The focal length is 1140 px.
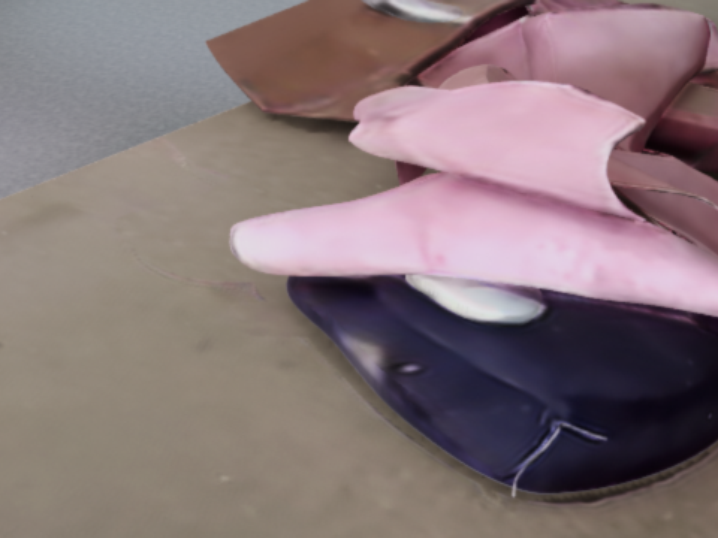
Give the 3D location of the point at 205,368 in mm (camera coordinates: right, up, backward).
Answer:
(-81, -52, -603)

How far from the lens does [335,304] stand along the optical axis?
1.985 ft

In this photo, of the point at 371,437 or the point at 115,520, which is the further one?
the point at 371,437

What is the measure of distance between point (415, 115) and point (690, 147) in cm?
29.0

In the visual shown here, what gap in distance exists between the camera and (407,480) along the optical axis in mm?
524

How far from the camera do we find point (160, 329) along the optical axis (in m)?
0.64

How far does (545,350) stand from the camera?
529 millimetres

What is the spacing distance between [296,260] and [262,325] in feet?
0.17

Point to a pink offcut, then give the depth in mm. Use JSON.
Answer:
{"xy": [530, 144], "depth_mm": 538}

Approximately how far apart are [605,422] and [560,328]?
0.186 feet

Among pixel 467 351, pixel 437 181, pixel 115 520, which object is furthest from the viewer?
pixel 437 181

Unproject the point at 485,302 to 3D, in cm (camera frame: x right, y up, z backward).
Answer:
(6.1, -1.6, -55.4)

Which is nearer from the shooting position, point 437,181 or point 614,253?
point 614,253

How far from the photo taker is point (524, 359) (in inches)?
20.69

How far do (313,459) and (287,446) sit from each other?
16 mm

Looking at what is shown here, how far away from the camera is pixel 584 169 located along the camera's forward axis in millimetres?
521

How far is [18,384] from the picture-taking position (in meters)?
0.59

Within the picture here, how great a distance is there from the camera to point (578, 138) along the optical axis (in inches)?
20.44
